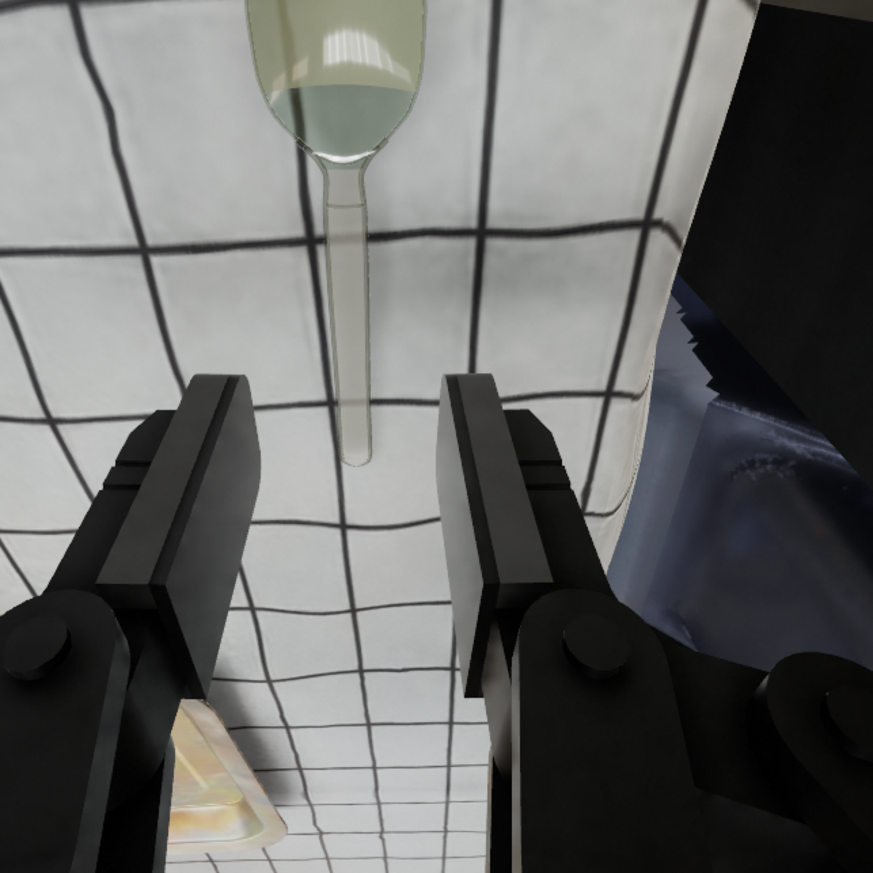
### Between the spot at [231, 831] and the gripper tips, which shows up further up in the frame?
the gripper tips

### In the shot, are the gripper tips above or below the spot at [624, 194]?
below

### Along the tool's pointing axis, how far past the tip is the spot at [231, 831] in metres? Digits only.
0.05

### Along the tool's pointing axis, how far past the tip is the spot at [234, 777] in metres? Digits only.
0.05

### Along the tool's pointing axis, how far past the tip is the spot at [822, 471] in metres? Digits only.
0.18

